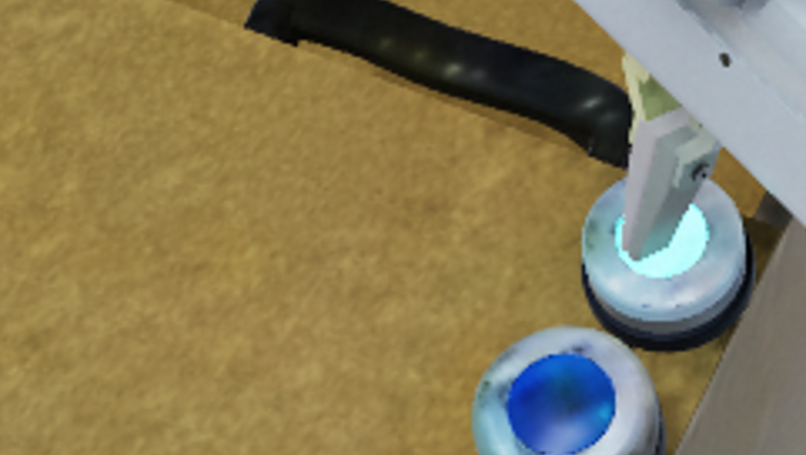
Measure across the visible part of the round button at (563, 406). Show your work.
Real size: about 4.0 cm
Edges: (509, 406), (615, 406)
Size in pixels = 615 - 509 = 106 px
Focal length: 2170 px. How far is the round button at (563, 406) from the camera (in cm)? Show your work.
Depth = focal length * real size / size in pixels = 2170 * 4.0 / 106 = 81.9 cm
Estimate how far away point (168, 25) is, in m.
0.965
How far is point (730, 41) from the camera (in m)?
0.726
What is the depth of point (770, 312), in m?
0.906
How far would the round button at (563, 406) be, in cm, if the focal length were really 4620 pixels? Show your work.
Depth = focal length * real size / size in pixels = 4620 * 4.0 / 106 = 174.3 cm
